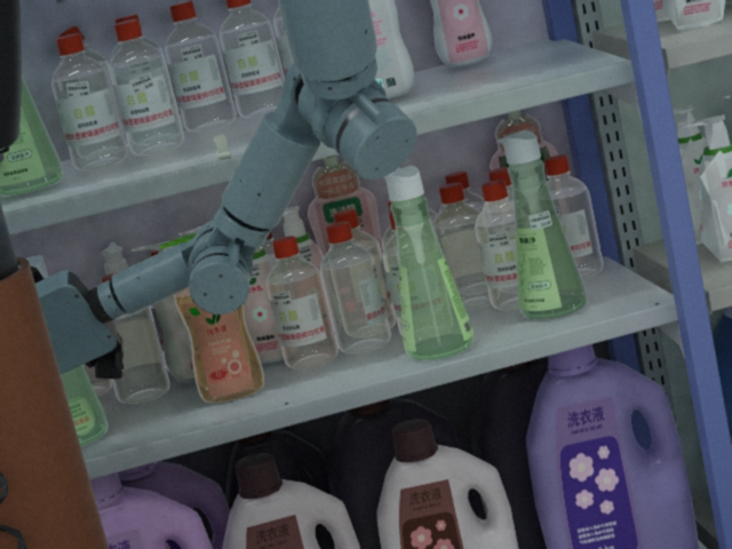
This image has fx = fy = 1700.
**how far away is pixel x=476, y=48 from the camera in this shot
(in cm) Leave out the unit.**
223

**how far away is pixel x=341, y=175 from the camera in this shot
(in cm) Leave out the unit.**
225

**how far away is pixel x=222, y=482 from the camera in this shot
(in cm) Leave out the unit.**
237

**how far away is pixel x=375, y=275 from the camera in this shot
(in cm) Leave out the unit.**
215

**how far away is pixel x=508, y=500 from the camera in this shot
(in cm) Leave out the unit.**
226

**how far away is pixel x=410, y=151 from the camera in this shot
(in cm) Leave out the unit.**
168

**What's the z-distance of pixel x=244, y=275 from the camera? (in cm) Leave out the unit.**
178

**Estimate the real-world distance between pixel x=410, y=151 and pixel x=508, y=500. (in cm) Leave out the unit.**
73

